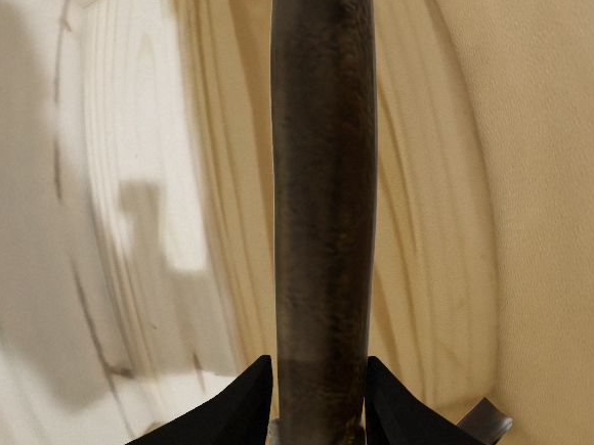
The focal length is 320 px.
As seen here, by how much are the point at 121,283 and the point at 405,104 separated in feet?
0.832

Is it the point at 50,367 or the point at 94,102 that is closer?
the point at 50,367

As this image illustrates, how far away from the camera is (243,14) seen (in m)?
0.198

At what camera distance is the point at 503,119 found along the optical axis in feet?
0.484

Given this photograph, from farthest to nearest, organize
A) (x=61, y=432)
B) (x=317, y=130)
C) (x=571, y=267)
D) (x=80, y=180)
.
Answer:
(x=80, y=180)
(x=61, y=432)
(x=571, y=267)
(x=317, y=130)

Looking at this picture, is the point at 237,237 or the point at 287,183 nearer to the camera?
the point at 287,183

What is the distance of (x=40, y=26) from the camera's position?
0.165 metres

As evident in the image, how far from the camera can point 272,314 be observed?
0.705ft

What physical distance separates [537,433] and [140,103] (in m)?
0.362

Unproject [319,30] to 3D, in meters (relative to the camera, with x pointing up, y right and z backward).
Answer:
(0.051, 0.006, -0.074)

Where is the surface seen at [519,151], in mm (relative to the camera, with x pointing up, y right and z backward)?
(37, 120, -139)

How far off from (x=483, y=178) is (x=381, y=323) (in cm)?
12.0

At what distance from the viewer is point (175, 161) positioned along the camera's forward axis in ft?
0.704

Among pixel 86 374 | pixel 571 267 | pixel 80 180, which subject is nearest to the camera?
pixel 571 267

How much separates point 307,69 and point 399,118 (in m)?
0.135

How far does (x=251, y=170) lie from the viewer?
20.7cm

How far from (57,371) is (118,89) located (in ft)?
0.729

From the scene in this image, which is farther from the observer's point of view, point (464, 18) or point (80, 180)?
point (80, 180)

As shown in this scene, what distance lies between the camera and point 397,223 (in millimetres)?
197

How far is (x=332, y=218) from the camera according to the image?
3.02 inches

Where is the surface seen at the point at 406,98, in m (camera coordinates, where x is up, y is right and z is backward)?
(0.081, 0.072, -0.188)

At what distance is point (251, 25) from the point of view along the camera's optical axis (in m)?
0.198

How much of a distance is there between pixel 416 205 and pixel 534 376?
0.449ft
